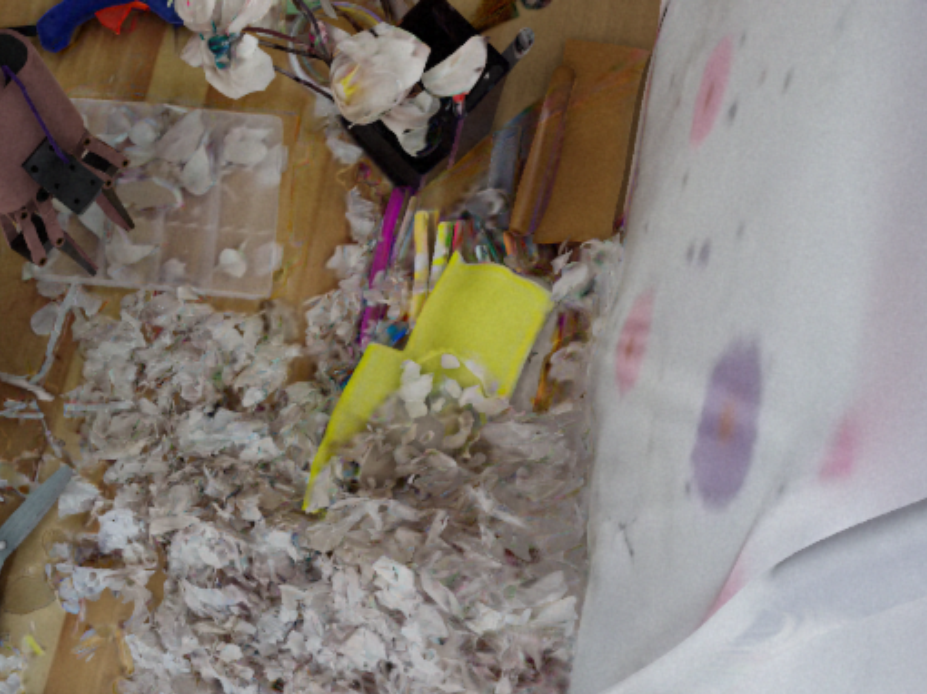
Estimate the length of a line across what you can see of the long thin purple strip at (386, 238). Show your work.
True span ≈ 8.7 cm
Endpoints: (375, 290), (398, 187)
Apparent span = √((398 - 375)² + (290 - 187)²) = 106 px
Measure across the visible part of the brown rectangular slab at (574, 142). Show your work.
True span ≈ 7.6 cm
Endpoints: (534, 134), (627, 154)
Apparent span = √((627 - 534)² + (154 - 134)²) = 95 px
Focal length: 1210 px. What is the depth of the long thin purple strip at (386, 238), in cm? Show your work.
Distance = focal length · true span / apparent span = 1210 · 8.7 / 106 = 99.3 cm
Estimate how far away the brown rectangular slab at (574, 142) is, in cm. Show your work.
Distance = focal length · true span / apparent span = 1210 · 7.6 / 95 = 96.8 cm
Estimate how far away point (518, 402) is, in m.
0.94
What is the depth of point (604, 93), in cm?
98.2
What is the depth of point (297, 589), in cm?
84.5
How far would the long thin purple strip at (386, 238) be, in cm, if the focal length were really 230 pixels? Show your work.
Distance = focal length · true span / apparent span = 230 · 8.7 / 106 = 18.9 cm
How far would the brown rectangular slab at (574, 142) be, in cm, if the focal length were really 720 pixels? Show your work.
Distance = focal length · true span / apparent span = 720 · 7.6 / 95 = 57.6 cm
